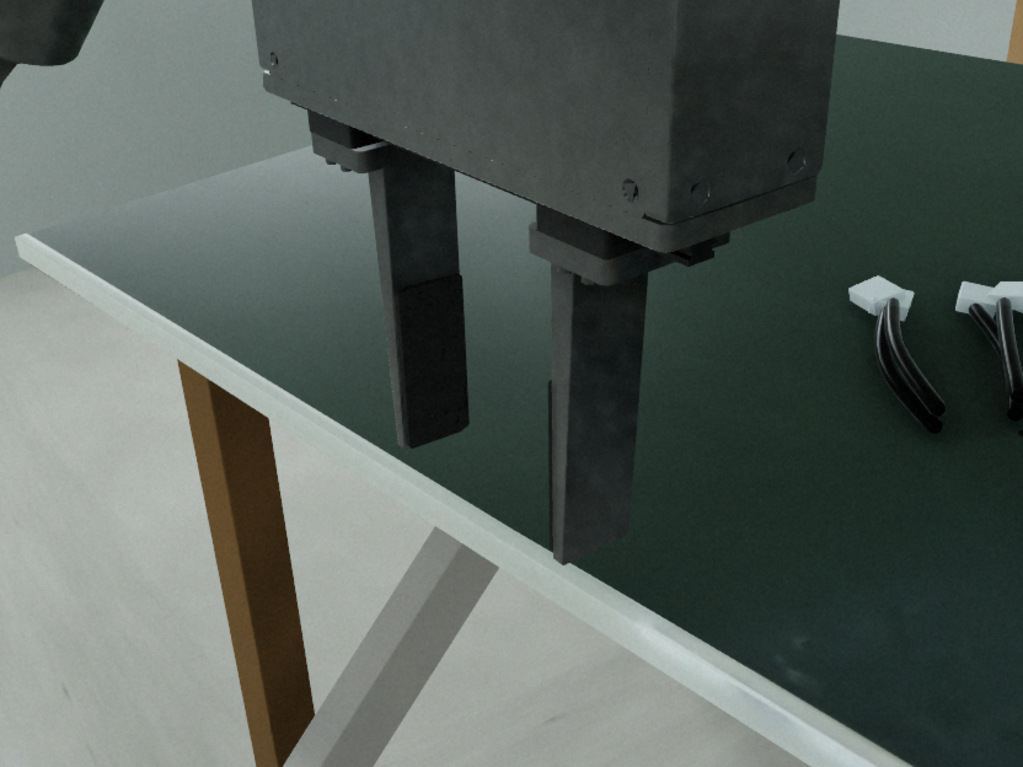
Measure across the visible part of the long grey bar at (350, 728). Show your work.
True size ≈ 5.1 cm
Endpoints: (319, 709), (383, 749)
Apparent size = sqrt((383 - 319)^2 + (749 - 709)^2) = 75 px
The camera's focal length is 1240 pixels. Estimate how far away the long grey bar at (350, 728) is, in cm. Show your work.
Depth = focal length * true size / apparent size = 1240 * 5.1 / 75 = 84.3 cm
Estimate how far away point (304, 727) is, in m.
1.082
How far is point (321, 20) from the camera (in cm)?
31.4
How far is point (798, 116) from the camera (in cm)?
24.2
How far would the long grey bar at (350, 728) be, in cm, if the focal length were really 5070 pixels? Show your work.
Depth = focal length * true size / apparent size = 5070 * 5.1 / 75 = 344.8 cm
